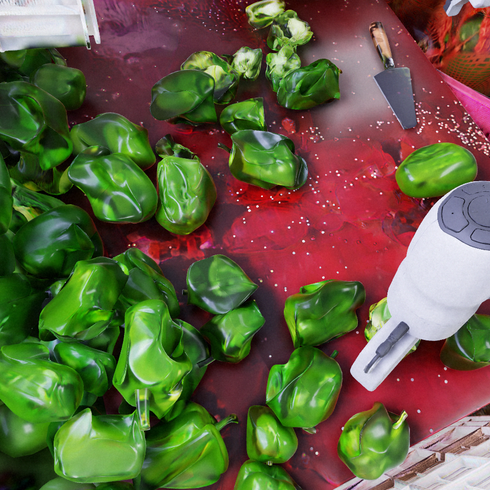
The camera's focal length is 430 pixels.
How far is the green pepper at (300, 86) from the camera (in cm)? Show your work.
Actual span ≈ 11.1 cm
Opposite edges: (276, 94), (338, 76)
Apparent span = √((338 − 276)² + (94 − 76)²) = 65 px
Distance from the camera = focal length × actual span / apparent span = 430 × 11.1 / 65 = 73.4 cm
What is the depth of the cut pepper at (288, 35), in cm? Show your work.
Actual span ≈ 7.1 cm
Opposite edges: (272, 19), (299, 45)
Apparent span = √((299 − 272)² + (45 − 19)²) = 37 px
Distance from the camera = focal length × actual span / apparent span = 430 × 7.1 / 37 = 82.5 cm
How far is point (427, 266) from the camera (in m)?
0.370
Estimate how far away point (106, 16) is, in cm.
81.5
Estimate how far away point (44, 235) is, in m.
0.531
